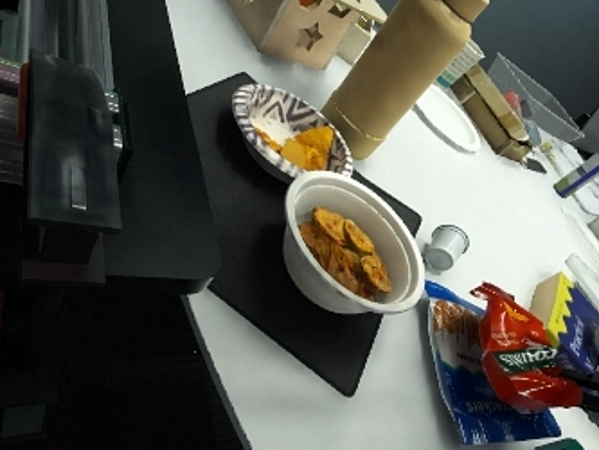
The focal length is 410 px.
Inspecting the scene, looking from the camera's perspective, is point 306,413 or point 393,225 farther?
point 393,225

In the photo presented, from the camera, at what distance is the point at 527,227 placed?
0.819 meters

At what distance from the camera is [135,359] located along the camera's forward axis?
0.995m

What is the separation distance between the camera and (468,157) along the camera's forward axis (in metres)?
0.872

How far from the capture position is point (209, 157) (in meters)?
0.426

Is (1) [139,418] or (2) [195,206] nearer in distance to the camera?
(2) [195,206]

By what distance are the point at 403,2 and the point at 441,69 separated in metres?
0.082

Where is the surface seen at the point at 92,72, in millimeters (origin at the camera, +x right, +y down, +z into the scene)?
(-80, -58, 177)

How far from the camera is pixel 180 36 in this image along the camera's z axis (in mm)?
540

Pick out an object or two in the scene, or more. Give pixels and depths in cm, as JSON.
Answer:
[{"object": "red snack bag", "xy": [511, 360], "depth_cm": 34.3}, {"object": "tan water bottle", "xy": [367, 105], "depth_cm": 52.6}]

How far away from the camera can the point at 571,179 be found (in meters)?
1.081

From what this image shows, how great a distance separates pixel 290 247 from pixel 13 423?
0.712 ft

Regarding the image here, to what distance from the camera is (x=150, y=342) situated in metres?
1.038

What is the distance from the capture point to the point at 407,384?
375mm

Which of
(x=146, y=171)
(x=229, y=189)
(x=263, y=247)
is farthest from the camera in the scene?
(x=229, y=189)

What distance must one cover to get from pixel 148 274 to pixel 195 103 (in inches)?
12.22

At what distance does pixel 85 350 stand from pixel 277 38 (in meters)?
0.786

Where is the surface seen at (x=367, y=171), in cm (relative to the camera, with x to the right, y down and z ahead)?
(9.9, -7.1, 59.1)
